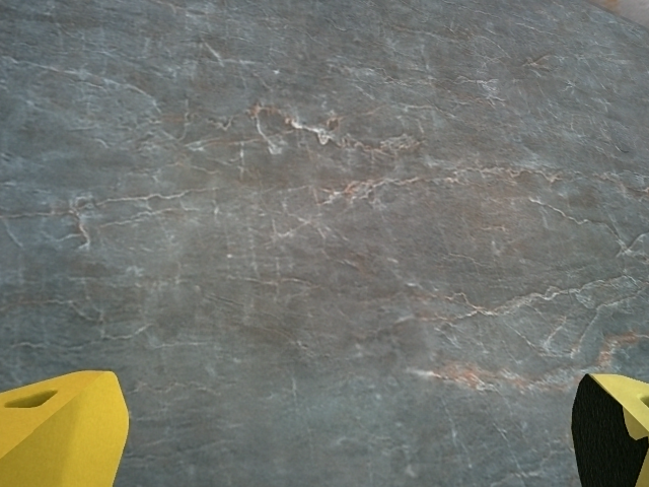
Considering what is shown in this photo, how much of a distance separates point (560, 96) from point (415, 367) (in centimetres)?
20.7

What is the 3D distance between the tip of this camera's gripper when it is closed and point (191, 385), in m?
0.109

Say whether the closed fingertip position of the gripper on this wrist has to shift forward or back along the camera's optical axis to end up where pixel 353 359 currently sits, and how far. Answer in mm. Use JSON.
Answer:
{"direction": "forward", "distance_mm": 117}

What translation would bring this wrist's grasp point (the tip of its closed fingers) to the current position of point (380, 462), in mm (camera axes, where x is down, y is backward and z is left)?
(50, -102, -16)

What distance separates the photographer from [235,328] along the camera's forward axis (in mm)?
207

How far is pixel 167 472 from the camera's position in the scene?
7.01 inches

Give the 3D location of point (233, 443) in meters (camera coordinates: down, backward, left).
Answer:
(0.066, -0.187, 0.030)

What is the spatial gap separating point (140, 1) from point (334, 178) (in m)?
0.125

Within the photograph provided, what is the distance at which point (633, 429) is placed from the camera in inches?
2.95

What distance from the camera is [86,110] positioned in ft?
0.763

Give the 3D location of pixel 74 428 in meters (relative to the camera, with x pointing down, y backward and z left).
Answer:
(0.027, -0.085, 0.037)

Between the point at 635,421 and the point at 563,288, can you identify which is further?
the point at 563,288

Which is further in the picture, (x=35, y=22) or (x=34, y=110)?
(x=35, y=22)

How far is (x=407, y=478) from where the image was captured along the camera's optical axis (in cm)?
19.8

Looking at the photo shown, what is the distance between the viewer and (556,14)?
0.378m

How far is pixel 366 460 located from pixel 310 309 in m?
0.058

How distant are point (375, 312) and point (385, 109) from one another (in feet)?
0.368

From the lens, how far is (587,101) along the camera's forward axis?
1.116 ft

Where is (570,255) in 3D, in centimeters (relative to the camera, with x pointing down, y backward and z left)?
(0.6, -27.4, -12.1)

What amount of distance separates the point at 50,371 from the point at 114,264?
4.2cm

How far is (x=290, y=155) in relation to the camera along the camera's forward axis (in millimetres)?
252

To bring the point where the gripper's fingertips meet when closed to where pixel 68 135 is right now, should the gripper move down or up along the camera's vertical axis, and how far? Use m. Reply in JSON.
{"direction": "up", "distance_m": 0.068}

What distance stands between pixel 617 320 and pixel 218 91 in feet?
0.699

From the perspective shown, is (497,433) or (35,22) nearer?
(497,433)

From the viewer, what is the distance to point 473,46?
0.332 metres

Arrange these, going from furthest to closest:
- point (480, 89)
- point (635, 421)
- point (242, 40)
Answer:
point (480, 89) → point (242, 40) → point (635, 421)

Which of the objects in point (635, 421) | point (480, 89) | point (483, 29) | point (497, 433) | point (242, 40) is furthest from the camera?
point (483, 29)
